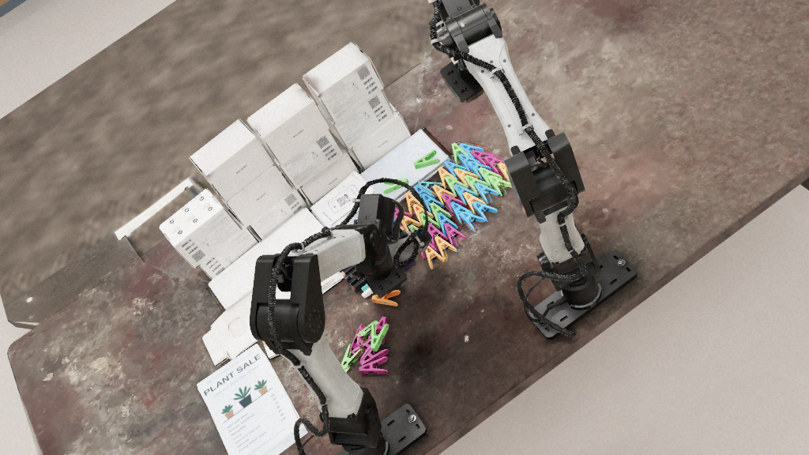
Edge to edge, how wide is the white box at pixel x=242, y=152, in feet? 0.4 ft.
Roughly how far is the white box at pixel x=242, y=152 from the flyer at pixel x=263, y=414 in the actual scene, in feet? 1.7 ft.
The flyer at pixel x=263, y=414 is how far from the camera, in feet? 5.6 ft.
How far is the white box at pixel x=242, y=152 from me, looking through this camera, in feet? 5.8 ft.
